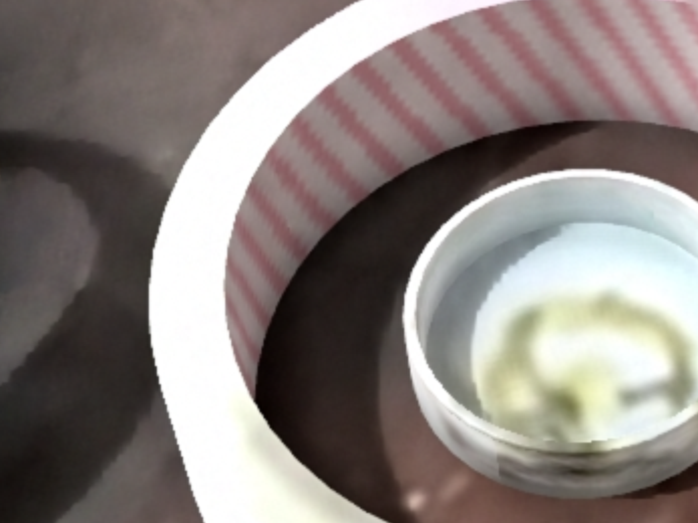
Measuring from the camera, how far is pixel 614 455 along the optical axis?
0.952ft

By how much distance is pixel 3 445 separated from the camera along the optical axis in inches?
12.24

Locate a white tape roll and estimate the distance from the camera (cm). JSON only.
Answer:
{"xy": [246, 228], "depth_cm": 30.3}

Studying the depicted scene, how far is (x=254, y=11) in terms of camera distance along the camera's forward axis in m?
0.348

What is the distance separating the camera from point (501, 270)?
1.038 ft

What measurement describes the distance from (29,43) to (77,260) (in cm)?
3.7

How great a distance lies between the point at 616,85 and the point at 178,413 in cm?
7.5

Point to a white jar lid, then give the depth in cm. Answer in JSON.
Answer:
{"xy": [584, 270], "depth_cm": 31.5}

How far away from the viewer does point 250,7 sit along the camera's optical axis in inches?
13.73

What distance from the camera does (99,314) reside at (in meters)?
0.321

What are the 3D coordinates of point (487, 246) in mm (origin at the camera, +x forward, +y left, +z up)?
(317, -16, 2)

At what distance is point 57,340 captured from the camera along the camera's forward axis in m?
0.319

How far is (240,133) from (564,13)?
41 mm

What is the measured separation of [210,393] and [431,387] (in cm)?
2.7

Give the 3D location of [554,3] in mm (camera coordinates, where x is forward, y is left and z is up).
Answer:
(314, -24, 30)

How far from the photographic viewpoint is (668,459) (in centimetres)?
29.4
